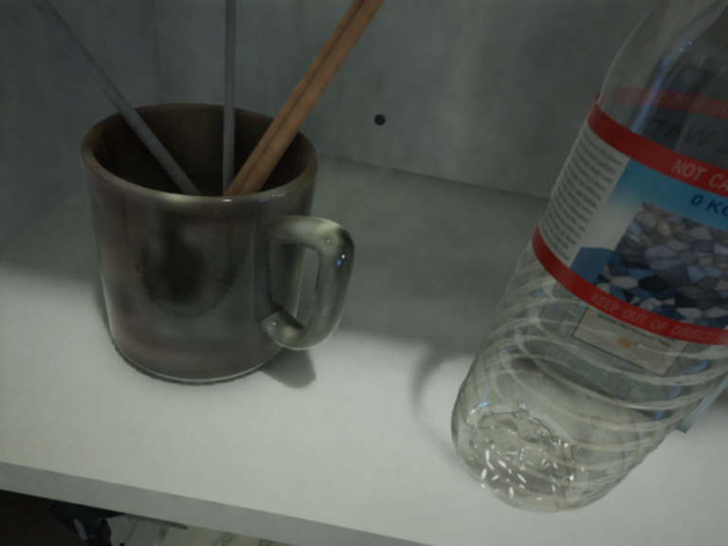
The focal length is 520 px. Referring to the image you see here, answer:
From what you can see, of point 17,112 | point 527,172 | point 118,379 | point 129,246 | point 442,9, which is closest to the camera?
point 129,246

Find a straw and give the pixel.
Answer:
[229, 146]

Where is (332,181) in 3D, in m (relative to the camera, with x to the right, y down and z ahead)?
(-0.022, -0.063, 0.358)

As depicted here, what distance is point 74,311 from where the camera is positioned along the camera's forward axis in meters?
0.225

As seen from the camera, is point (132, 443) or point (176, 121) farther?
point (176, 121)

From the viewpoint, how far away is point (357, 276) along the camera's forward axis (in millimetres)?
276

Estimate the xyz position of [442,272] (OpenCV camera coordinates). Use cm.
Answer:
(4.4, 0.0, 29.0)

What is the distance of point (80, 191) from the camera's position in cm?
30.2

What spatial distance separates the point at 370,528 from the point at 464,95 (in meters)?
0.281

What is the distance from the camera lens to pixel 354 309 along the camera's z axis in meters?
0.254

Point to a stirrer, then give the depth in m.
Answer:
[339, 51], 0.193 m

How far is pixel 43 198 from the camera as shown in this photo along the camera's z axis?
273mm

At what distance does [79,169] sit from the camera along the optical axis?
11.76 inches

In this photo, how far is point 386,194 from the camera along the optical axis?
1.163ft

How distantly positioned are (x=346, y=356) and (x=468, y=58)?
221 millimetres

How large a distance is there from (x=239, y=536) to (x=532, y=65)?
1.927ft

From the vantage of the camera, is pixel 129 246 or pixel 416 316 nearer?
pixel 129 246

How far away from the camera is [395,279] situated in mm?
279

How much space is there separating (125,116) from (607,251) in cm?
16.7
